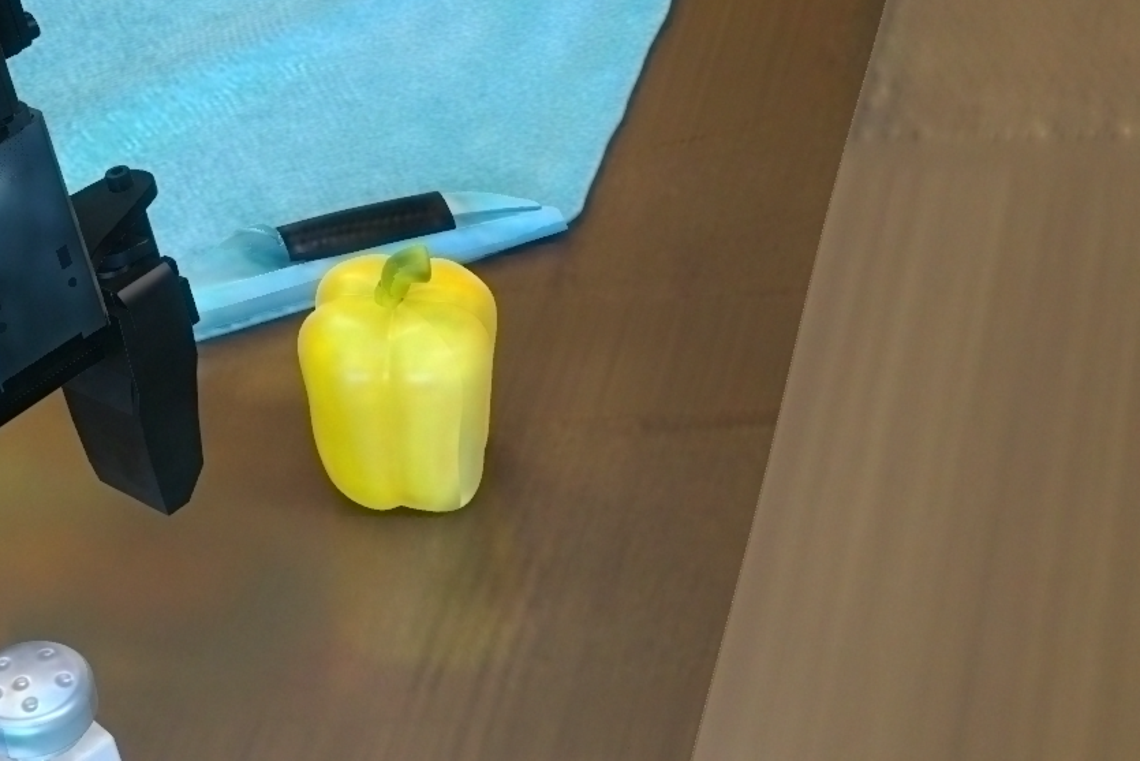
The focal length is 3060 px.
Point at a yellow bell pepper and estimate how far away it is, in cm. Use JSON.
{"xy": [415, 340], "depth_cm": 70.8}
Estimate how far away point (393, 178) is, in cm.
84.1
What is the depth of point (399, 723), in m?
0.688
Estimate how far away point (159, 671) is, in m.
0.706
